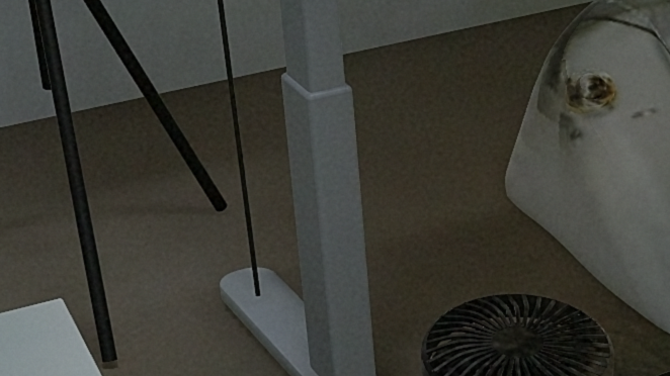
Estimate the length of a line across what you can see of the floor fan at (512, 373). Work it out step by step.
Real span ≈ 20.2 cm
Edges: (422, 373), (613, 373)
Span in the image = 613 − 422 = 191 px
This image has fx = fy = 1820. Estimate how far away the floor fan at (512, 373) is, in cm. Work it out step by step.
Depth = focal length × real span ÷ span in the image = 1820 × 20.2 ÷ 191 = 192.5 cm
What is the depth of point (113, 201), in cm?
255.4
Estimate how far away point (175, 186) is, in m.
2.59
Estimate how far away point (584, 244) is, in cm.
226.7
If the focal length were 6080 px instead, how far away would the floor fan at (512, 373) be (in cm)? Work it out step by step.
Depth = focal length × real span ÷ span in the image = 6080 × 20.2 ÷ 191 = 643.0 cm
